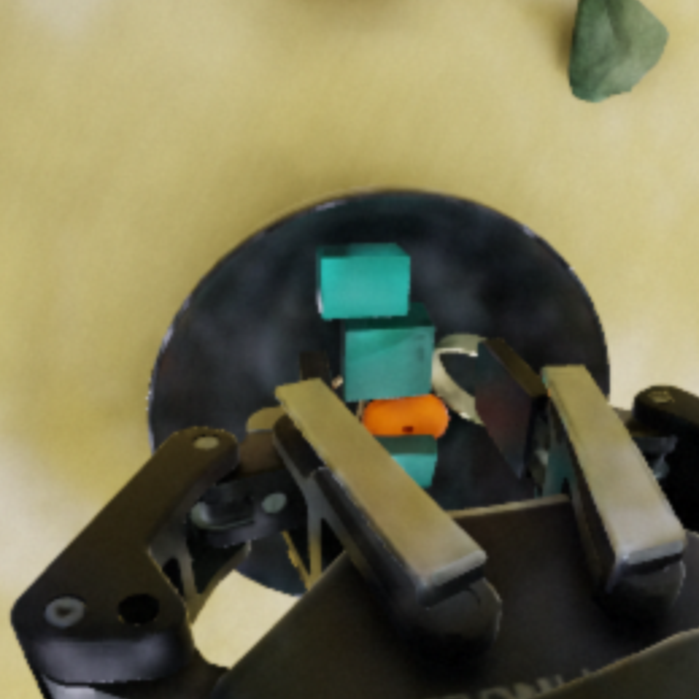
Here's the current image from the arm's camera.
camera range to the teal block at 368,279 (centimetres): 23.6
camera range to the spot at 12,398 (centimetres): 27.4
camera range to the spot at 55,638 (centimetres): 6.7
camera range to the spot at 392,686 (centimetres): 6.6
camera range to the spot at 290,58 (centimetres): 23.1
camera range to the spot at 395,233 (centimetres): 25.8
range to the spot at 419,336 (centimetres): 24.6
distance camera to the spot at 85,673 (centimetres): 6.9
